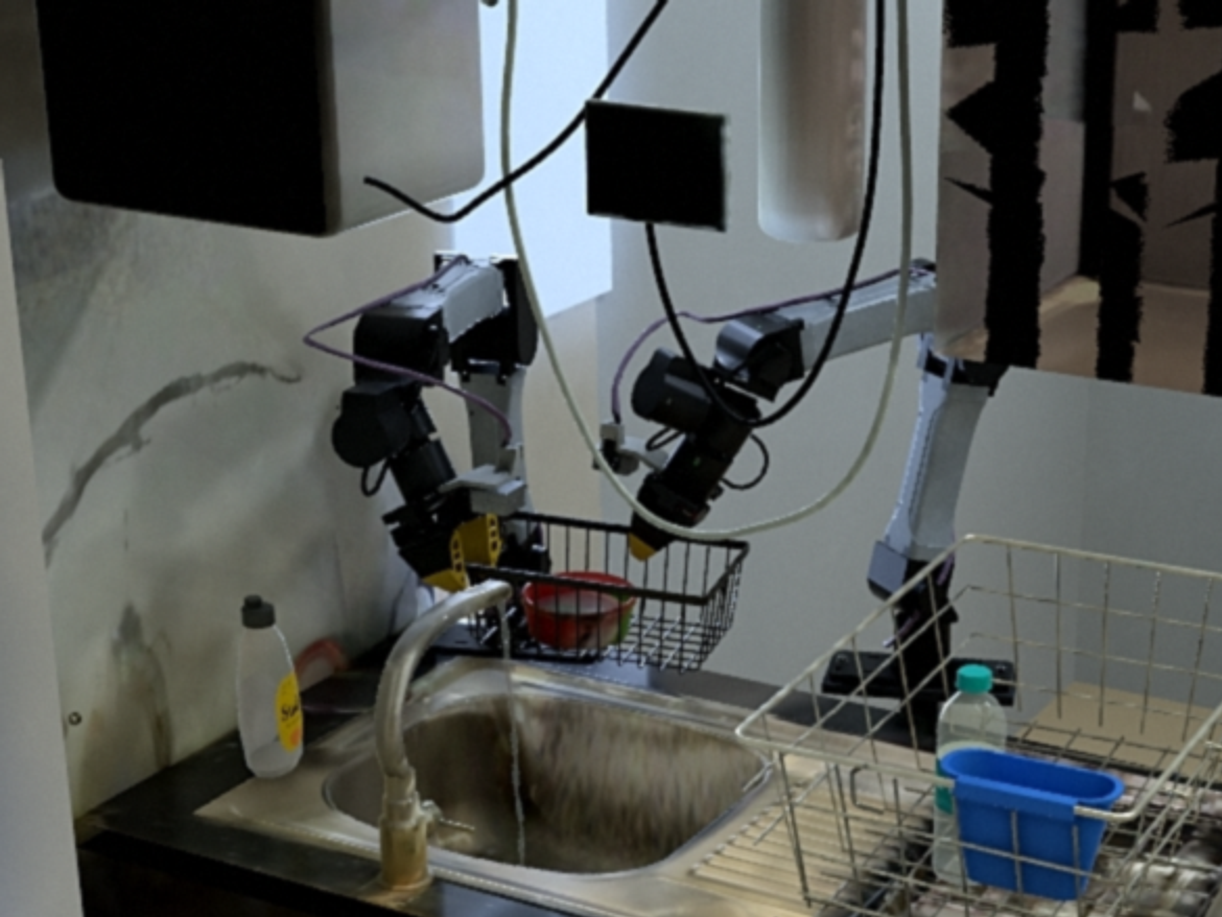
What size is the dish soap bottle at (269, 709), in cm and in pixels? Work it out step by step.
Real span ≈ 15.5 cm
Opposite edges: (263, 628), (274, 776)
Span in pixels = √((274 − 263)² + (776 − 628)²) = 148 px
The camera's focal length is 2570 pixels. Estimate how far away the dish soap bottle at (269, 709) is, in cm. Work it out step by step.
Distance from the camera = focal length × real span ÷ span in pixels = 2570 × 15.5 ÷ 148 = 269.2 cm
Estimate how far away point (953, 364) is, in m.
2.669
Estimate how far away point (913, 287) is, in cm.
263.0
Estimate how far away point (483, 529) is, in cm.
252.6
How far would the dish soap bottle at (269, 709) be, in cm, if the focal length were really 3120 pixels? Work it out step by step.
Distance from the camera = focal length × real span ÷ span in pixels = 3120 × 15.5 ÷ 148 = 326.8 cm
